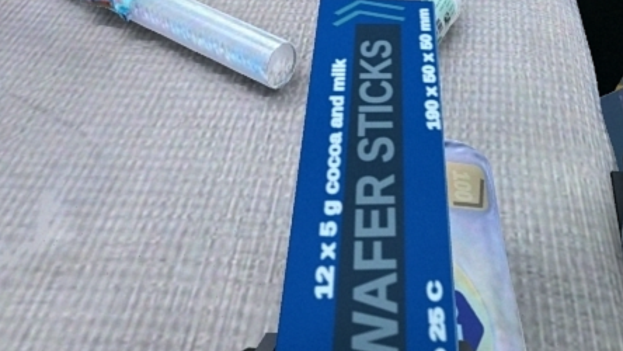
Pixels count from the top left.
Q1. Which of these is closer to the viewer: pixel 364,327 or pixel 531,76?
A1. Pixel 364,327.

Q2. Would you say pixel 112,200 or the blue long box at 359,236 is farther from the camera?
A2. Pixel 112,200.

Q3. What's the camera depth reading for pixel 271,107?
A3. Around 419 mm.

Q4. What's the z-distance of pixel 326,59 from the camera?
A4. Around 186 mm.

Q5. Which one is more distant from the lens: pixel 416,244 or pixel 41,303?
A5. Pixel 41,303.

